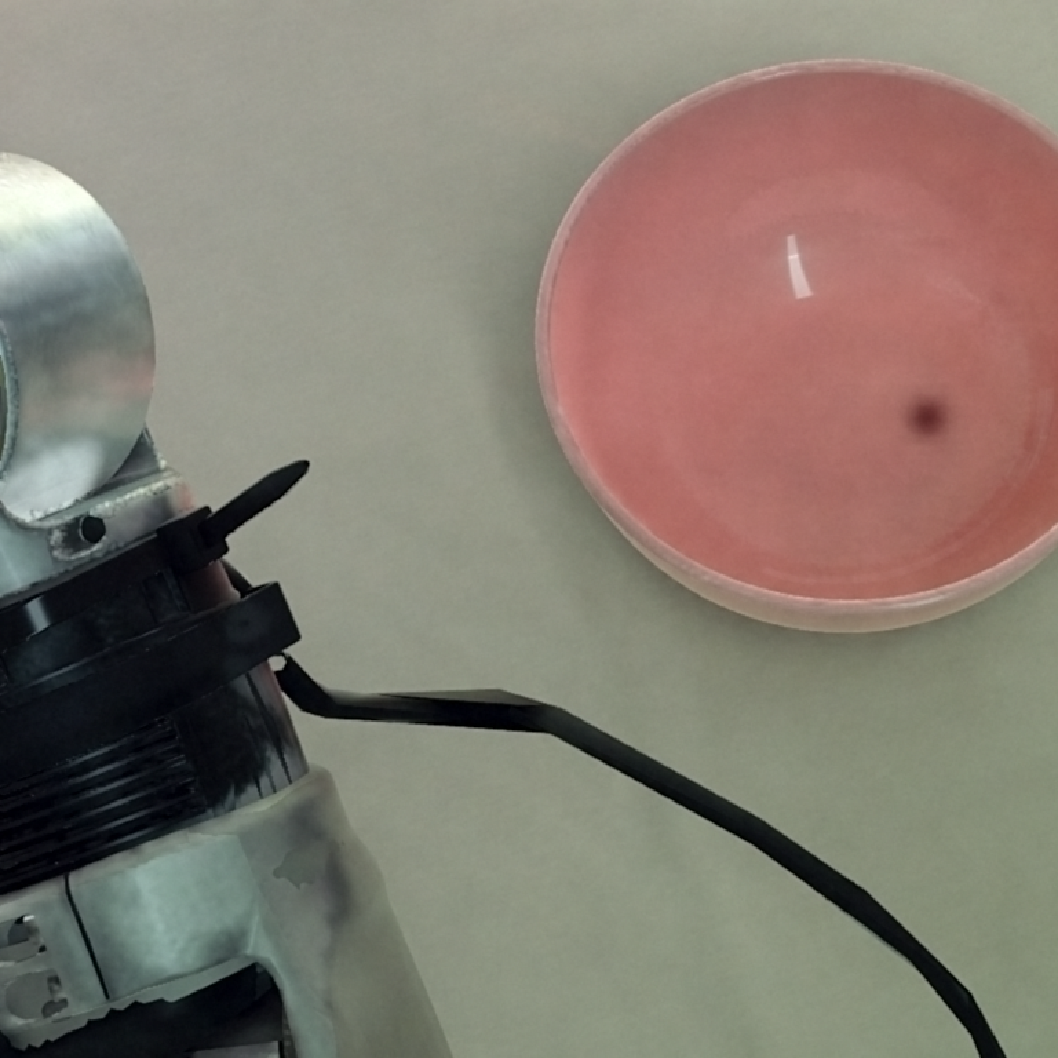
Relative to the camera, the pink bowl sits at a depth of 0.733 metres.
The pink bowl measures 0.133 metres across.
